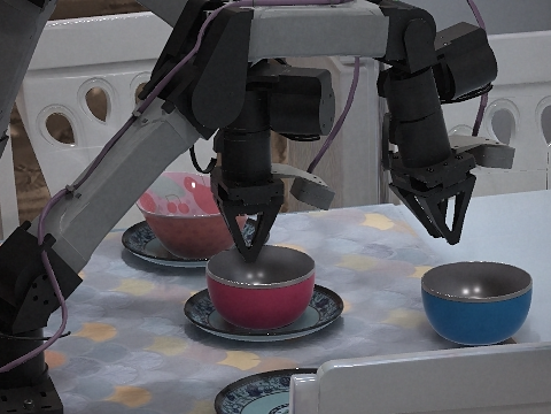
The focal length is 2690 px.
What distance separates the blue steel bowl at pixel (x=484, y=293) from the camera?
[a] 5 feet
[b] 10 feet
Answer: b
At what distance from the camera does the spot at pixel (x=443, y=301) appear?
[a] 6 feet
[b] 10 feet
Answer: b
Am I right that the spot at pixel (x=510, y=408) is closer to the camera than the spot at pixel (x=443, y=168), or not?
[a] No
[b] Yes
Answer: b
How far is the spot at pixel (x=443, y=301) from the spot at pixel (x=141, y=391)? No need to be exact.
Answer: 1 foot.
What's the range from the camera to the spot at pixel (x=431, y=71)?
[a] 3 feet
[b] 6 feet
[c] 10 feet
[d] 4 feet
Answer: c
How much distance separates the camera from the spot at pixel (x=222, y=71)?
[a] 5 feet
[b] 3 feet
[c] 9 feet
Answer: c
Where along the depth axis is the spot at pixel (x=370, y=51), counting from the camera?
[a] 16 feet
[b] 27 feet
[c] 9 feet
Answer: c
